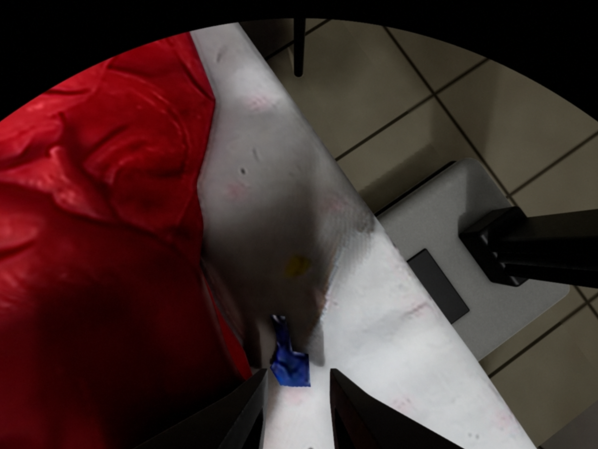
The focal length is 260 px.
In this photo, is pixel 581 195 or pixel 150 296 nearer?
pixel 150 296

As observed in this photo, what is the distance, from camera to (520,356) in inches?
34.98

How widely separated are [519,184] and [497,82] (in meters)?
0.384

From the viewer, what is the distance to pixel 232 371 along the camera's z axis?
0.091m

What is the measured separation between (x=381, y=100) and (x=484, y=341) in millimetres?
823

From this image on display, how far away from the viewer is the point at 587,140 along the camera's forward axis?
37.51 inches

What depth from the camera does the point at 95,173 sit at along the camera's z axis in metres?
0.111

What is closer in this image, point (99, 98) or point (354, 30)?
point (99, 98)

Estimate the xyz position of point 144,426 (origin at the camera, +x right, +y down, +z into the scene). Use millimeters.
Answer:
(-47, 61, 80)

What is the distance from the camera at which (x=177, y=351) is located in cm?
8.9

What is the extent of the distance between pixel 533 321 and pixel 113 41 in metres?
1.250

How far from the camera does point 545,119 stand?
3.137 feet

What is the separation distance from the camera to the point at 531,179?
3.076ft

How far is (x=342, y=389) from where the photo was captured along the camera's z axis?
0.083 metres

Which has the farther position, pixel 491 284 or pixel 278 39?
pixel 278 39

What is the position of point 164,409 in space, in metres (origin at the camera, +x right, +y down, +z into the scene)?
(-0.041, 0.057, 0.081)

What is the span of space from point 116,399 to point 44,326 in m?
0.037
